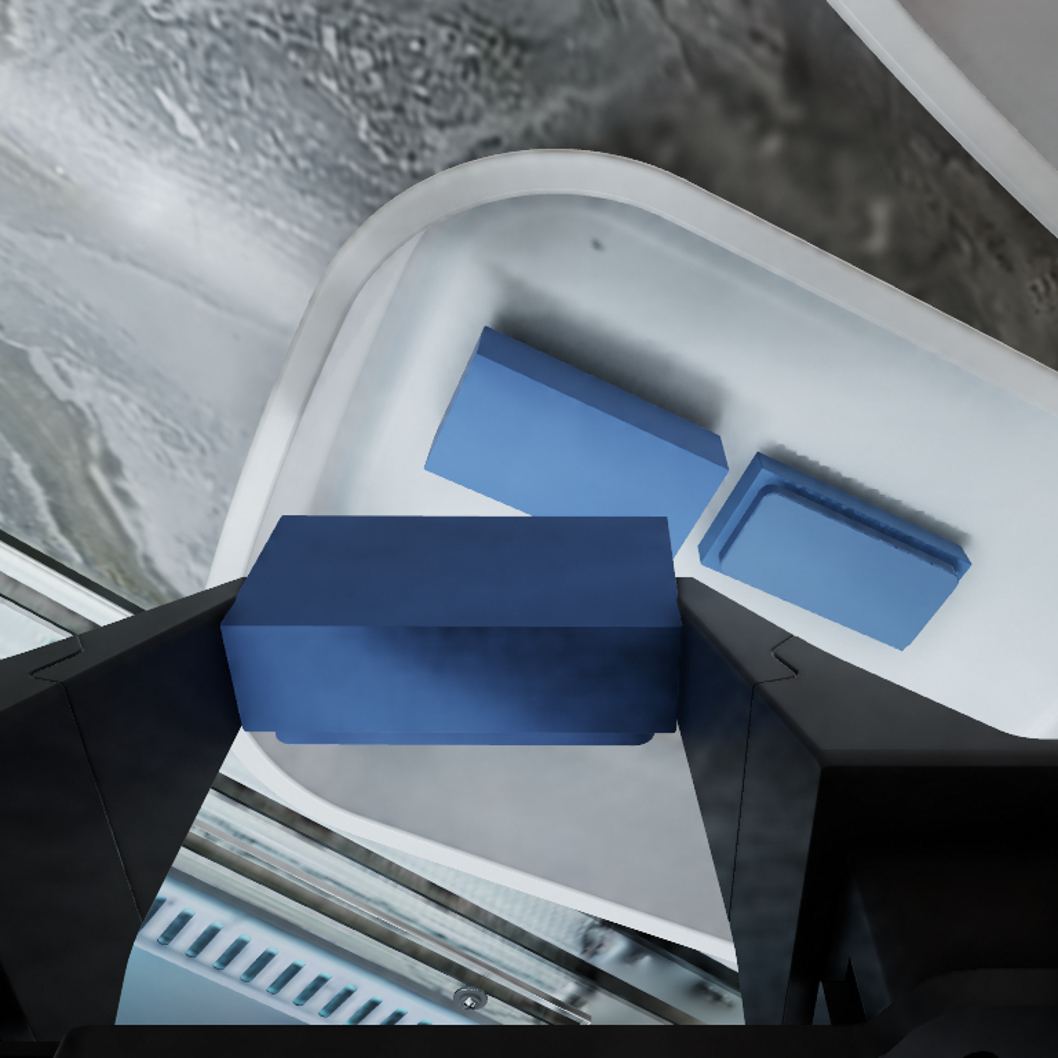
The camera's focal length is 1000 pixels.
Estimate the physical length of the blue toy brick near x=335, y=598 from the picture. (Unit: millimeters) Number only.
64
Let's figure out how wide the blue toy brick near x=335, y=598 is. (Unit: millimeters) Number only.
37
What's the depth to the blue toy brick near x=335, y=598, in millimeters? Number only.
143
